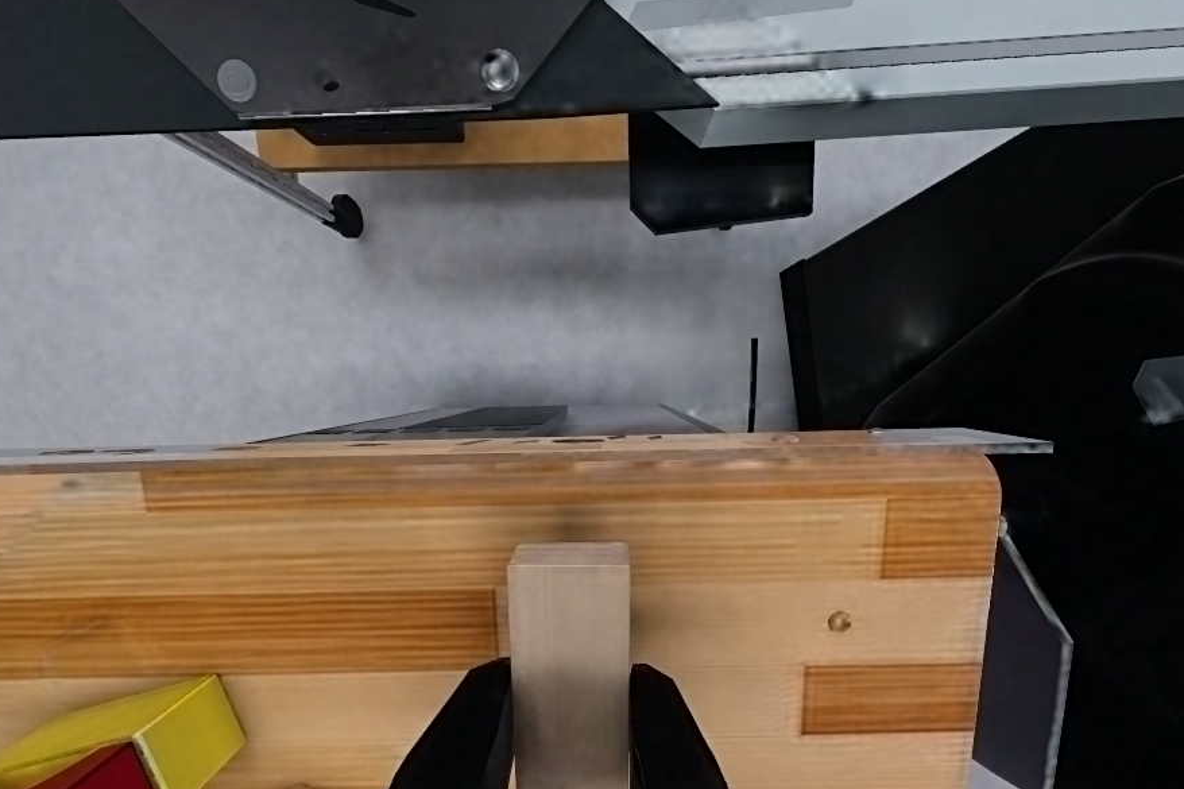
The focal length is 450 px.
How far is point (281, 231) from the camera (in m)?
0.647
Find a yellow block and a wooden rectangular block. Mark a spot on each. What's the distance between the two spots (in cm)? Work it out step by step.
Yellow block: pixel (192, 720), depth ≈ 14.9 cm
Wooden rectangular block: pixel (575, 746), depth ≈ 11.3 cm
Offset in the image plane ≈ 13.0 cm
Depth offset = 14.9 - 11.3 = 3.6 cm
Total distance = √(offset in the image plane² + depth offset²) = √(13.0² + 3.6²) = 13.5 cm
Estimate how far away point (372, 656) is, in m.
0.161
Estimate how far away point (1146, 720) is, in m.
0.237
